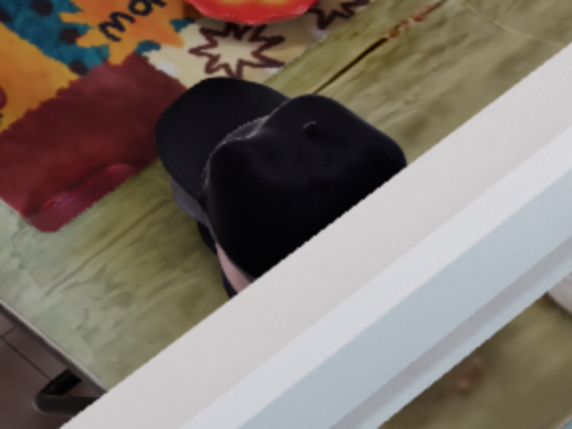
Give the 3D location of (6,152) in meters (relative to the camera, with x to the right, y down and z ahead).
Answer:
(-0.275, -0.061, 2.975)

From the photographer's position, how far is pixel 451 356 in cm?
219.0

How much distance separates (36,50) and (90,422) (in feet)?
3.182

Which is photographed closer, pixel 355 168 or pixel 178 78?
pixel 355 168

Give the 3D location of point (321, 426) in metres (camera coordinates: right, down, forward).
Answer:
(0.025, 0.150, 2.134)

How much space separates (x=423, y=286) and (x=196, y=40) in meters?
0.986

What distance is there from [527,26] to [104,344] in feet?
1.910

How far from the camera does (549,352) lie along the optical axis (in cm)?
279.2

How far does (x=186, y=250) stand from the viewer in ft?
9.473

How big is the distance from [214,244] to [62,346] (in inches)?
6.72

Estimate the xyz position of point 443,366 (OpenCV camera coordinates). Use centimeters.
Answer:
(11.5, 11.0, 218.8)

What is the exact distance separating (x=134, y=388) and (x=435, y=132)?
0.869 m

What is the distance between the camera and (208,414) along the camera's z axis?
2.057 meters

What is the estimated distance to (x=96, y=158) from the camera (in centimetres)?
296.6

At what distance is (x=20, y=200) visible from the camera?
2.932 m

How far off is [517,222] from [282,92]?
0.867 metres

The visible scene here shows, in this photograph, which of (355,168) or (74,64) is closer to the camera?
(355,168)

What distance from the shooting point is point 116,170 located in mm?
2955

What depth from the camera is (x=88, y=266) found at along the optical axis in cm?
287.8

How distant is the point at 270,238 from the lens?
8.725 ft
